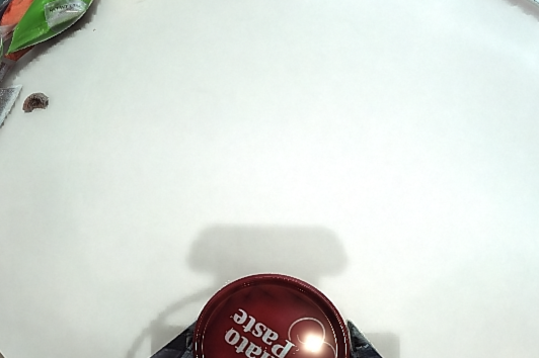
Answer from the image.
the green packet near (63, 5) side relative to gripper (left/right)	left
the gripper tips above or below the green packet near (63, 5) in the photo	below
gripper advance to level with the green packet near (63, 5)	187 millimeters
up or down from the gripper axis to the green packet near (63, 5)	up
